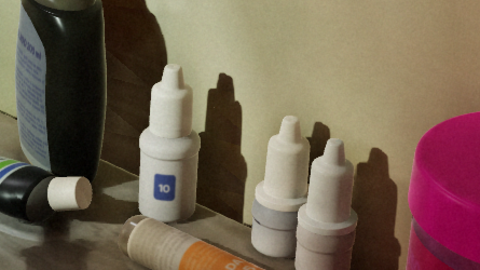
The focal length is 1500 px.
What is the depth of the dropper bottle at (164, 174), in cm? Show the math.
Real size ≈ 2.5 cm
Edge pixels: (140, 173), (197, 176)
Size in pixels = sqrt((197 - 140)^2 + (176 - 173)^2) = 57 px
Depth = focal length * real size / size in pixels = 1500 * 2.5 / 57 = 65.8 cm
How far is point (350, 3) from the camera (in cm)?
61.9
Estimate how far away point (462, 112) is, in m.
0.600
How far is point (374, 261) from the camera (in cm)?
64.9
